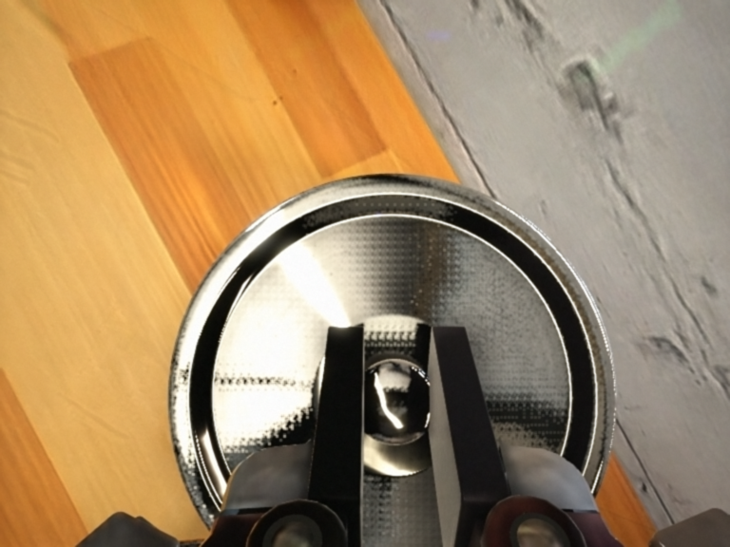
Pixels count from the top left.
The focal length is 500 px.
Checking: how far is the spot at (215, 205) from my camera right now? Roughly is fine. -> About 0.17m.
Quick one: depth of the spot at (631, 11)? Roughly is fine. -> About 0.11m.
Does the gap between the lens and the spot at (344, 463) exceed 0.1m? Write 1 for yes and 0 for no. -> 0
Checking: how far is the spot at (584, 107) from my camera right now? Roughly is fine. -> About 0.13m.
